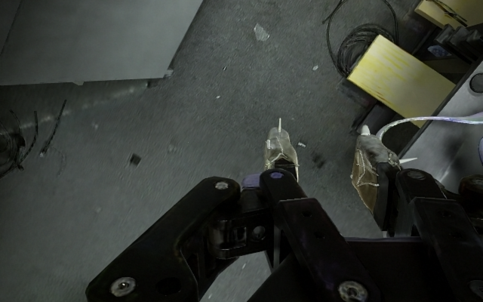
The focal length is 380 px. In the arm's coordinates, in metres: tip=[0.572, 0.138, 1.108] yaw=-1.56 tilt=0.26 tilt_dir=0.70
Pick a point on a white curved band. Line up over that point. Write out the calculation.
White curved band: at (479, 119)
Spot straight below the gripper: (311, 83)
Error right in the image ≈ 0.162 m
Error up in the image ≈ -0.012 m
Image right, in the arm's axes = (cos(yaw), sin(yaw)) = (cos(-1.56), sin(-1.56)) = (0.011, -1.000)
Image up, in the arm's axes = (-sin(yaw), cos(yaw)) = (1.000, 0.011)
Move = error right · image right + error up · image up = 0.162 · (0.011, -1.000) + (-0.012) · (1.000, 0.011) = (-0.010, -0.162) m
Target = tip + move = (0.572, 0.138) + (-0.010, -0.162) = (0.562, -0.024) m
Distance to move = √((-0.010)² + (-0.162)²) = 0.162 m
Lined up already (within 0.02 m)? 0.162 ≥ 0.02, so no
